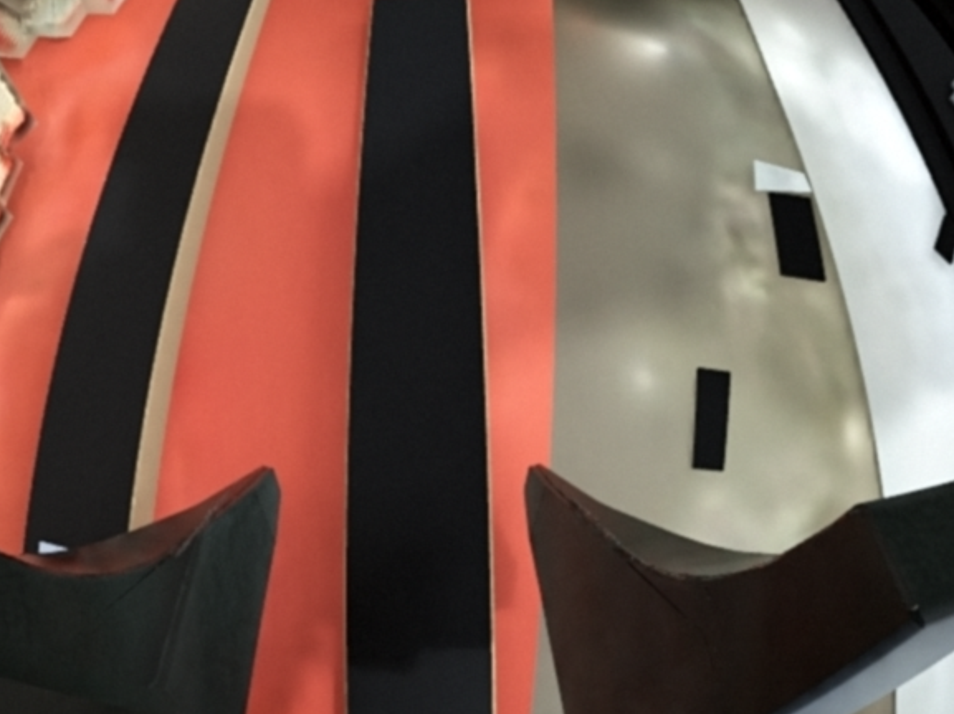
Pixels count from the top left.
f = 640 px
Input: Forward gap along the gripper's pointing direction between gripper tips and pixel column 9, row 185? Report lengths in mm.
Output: 109 millimetres
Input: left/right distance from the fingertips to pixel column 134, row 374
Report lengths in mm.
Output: 84 millimetres to the left
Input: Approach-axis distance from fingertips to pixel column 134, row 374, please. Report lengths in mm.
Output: 42 millimetres
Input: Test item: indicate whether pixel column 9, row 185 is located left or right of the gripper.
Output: left
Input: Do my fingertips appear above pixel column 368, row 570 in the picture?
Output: yes
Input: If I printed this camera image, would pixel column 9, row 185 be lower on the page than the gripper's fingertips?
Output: no
